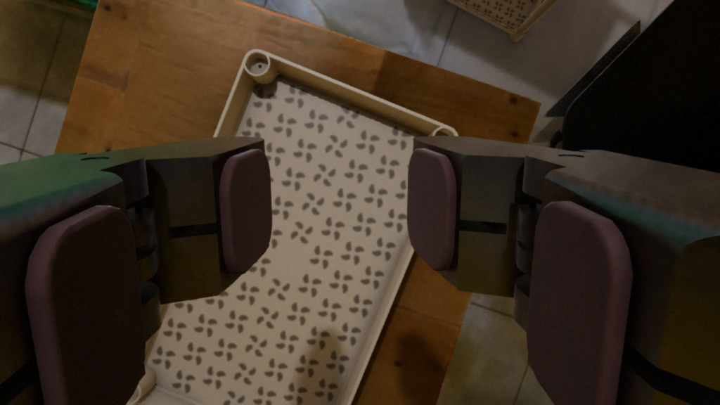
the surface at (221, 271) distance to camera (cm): 11.2
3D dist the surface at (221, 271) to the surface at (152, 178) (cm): 2.7
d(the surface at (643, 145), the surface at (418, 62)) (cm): 57.3
